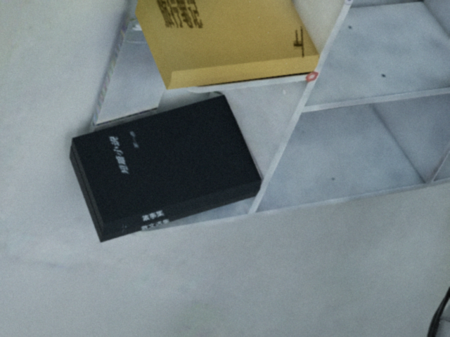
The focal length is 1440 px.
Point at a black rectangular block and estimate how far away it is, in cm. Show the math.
Location: (146, 165)
Edge pixels: (85, 187), (245, 141)
Size in the image = √((245 − 85)² + (187 − 141)²) = 166 px
Actual size ≈ 23.1 cm
Distance = focal length × actual size ÷ size in the image = 1440 × 23.1 ÷ 166 = 200.4 cm
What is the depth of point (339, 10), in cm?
173.6
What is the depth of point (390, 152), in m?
2.166
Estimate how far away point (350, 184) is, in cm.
209.1
